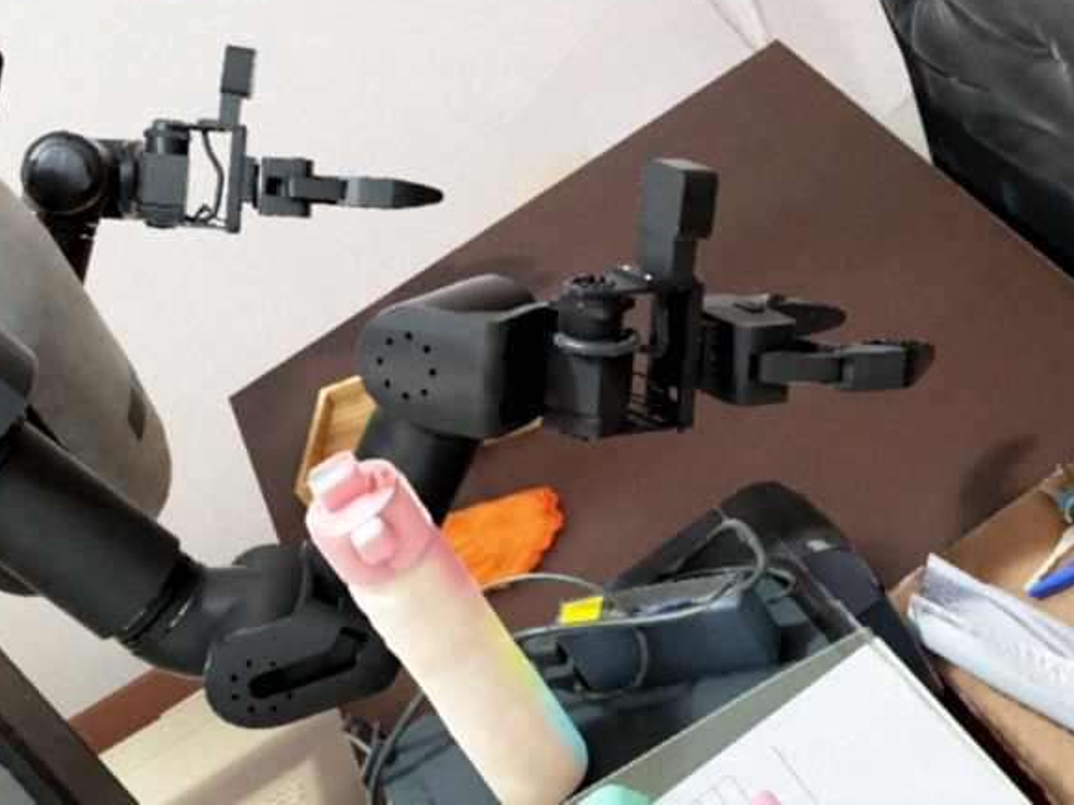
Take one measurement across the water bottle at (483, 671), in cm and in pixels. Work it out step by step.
Real size ≈ 6.0 cm
Endpoints: (436, 706), (518, 647)
Size in the image = √((518 - 436)² + (706 - 647)²) = 101 px
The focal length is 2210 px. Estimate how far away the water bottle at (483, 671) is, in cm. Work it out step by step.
Depth = focal length · real size / size in the image = 2210 · 6.0 / 101 = 131.3 cm
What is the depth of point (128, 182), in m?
2.020
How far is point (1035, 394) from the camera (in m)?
1.717
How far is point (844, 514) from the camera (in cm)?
171.4
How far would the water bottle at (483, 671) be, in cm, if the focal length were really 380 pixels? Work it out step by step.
Depth = focal length · real size / size in the image = 380 · 6.0 / 101 = 22.6 cm
